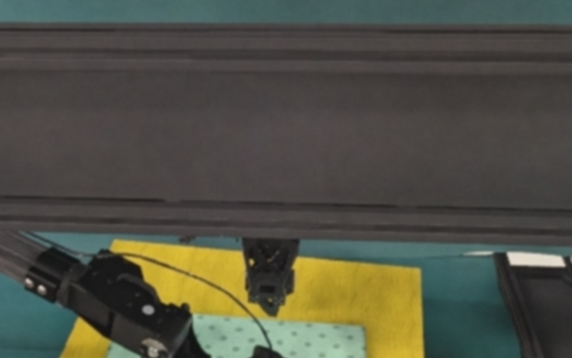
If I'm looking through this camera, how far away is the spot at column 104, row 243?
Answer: The camera's distance to the spot at column 104, row 243 comes out to 140.7cm.
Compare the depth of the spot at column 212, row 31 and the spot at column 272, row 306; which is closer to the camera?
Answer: Looking at the spot at column 212, row 31 and the spot at column 272, row 306, what sits nearer the lens is the spot at column 212, row 31.
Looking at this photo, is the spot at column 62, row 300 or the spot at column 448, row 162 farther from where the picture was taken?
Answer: Depth comparison of the spot at column 62, row 300 and the spot at column 448, row 162: the farther is the spot at column 62, row 300.
